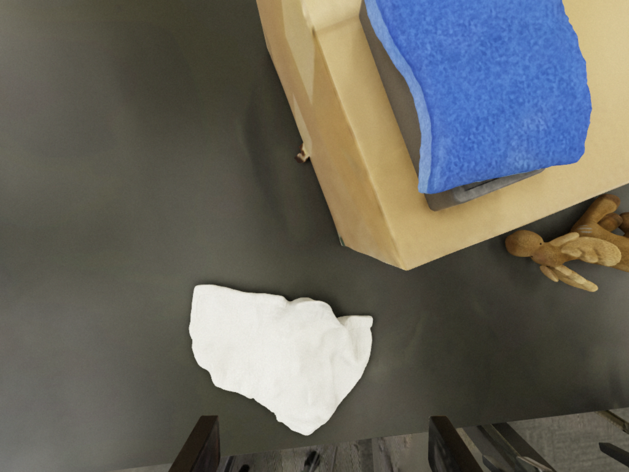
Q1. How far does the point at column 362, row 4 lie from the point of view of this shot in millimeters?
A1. About 127 mm.

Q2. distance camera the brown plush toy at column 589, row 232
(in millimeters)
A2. About 364 mm.

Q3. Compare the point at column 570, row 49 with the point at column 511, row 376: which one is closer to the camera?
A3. The point at column 570, row 49.

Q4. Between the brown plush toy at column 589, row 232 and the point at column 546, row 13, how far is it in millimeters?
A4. About 440 mm.

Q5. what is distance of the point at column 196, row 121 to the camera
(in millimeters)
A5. About 396 mm.

